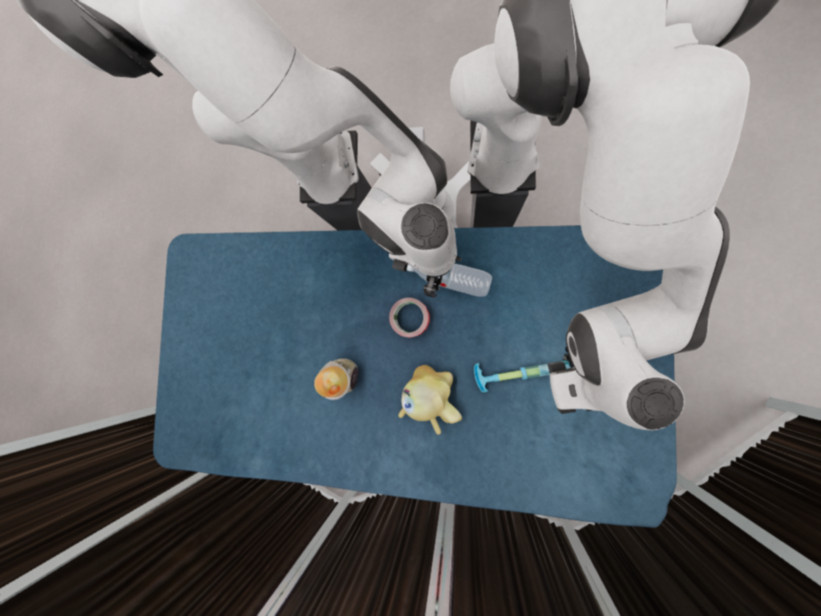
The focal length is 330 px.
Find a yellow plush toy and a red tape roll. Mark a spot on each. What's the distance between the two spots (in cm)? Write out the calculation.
Yellow plush toy: at (427, 391), depth ≈ 81.1 cm
Red tape roll: at (394, 310), depth ≈ 88.8 cm
Difference across the image ≈ 21.3 cm
Depth difference = 88.8 - 81.1 = 7.7 cm
Total distance = √(difference across the image² + depth difference²) = √(21.3² + 7.7²) = 22.6 cm
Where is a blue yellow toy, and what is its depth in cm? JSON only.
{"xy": [540, 368], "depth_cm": 83.7}
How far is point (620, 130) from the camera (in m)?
0.259
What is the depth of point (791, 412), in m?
1.279
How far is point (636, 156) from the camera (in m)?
0.259
